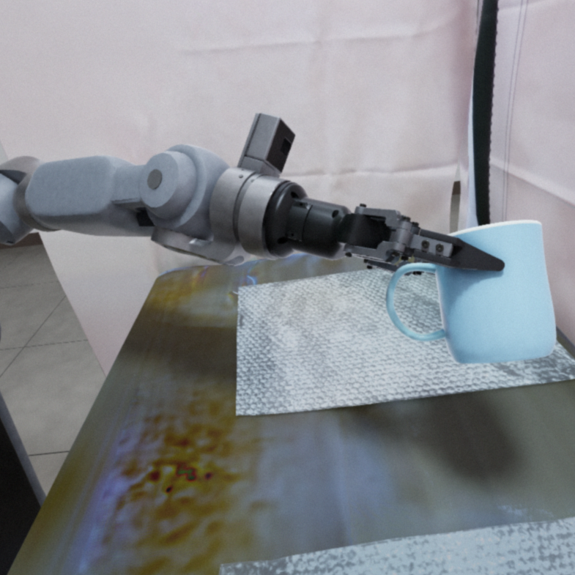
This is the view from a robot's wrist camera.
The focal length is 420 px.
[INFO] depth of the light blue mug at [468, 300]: 11.8 in
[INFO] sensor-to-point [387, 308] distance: 13.7 in
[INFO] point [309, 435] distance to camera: 17.4 in
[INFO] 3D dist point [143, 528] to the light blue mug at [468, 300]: 13.5 in
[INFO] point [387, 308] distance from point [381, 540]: 7.6 in
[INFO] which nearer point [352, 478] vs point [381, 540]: Point [381, 540]
